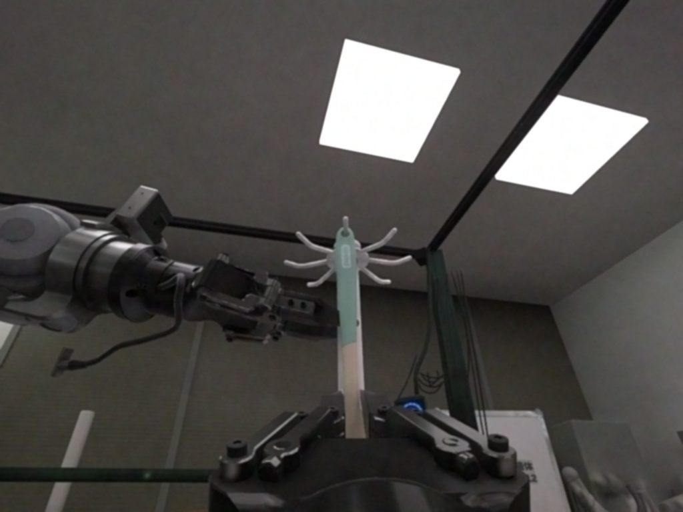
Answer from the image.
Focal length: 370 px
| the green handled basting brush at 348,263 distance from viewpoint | 28 centimeters |
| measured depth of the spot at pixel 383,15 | 170 centimeters |
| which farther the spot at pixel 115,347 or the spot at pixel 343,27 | the spot at pixel 343,27 |
